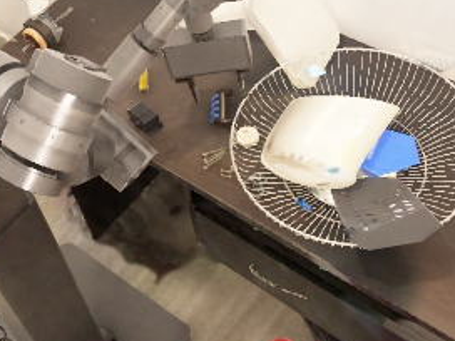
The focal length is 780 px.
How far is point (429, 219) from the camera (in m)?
1.208
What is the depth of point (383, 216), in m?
1.241
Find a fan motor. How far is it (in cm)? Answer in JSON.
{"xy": [46, 30], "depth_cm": 165.3}
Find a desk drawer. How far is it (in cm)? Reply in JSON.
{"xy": [263, 269], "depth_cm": 160.5}
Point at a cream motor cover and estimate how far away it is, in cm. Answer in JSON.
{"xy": [320, 146], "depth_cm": 132.4}
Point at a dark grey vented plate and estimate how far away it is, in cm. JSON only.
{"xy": [393, 213], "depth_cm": 124.4}
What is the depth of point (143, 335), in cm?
207.6
